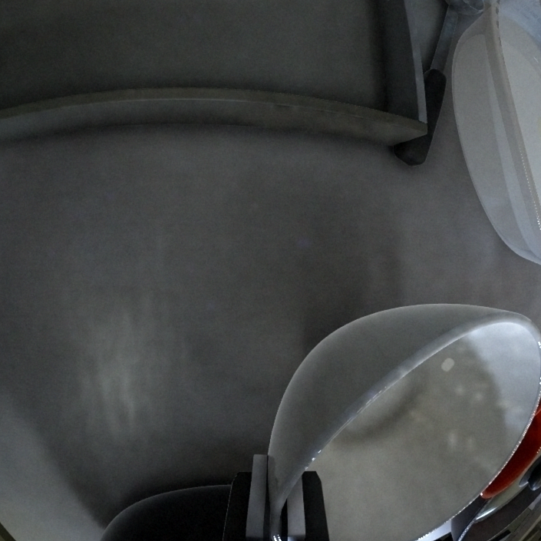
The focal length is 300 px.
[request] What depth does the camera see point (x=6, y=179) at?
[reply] 11.8 cm
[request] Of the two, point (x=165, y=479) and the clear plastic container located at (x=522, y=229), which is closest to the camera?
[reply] the clear plastic container located at (x=522, y=229)
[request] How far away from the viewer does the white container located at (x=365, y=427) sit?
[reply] 15.4 cm
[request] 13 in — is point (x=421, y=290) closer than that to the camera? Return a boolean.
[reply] true
